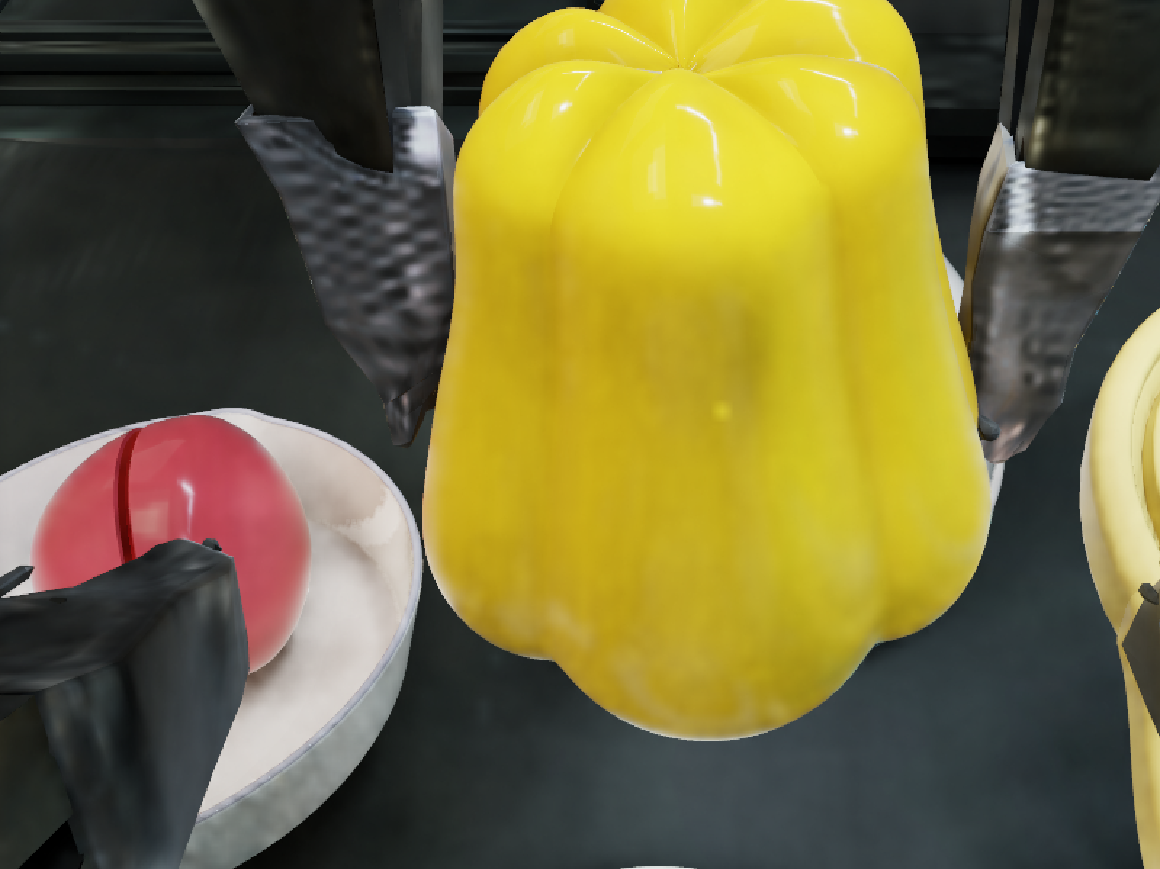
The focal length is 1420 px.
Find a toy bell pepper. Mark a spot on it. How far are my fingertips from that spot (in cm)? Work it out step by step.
Where the fingertips would meet: at (691, 577), depth: about 11.2 cm
Toy bell pepper: at (640, 438), depth: about 10.0 cm
Ahead = object depth - fingertip depth = 10.0 - 11.2 = -1.2 cm
Right of the fingertips: about -0.3 cm
Down from the fingertips: about -1.1 cm
Total distance = sqrt(ahead^2 + right^2 + down^2) = sqrt((-1.2)^2 + (-0.3)^2 + (-1.1)^2) = 1.7 cm
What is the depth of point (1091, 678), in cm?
30.8
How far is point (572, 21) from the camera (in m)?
0.101
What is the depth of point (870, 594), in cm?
11.7
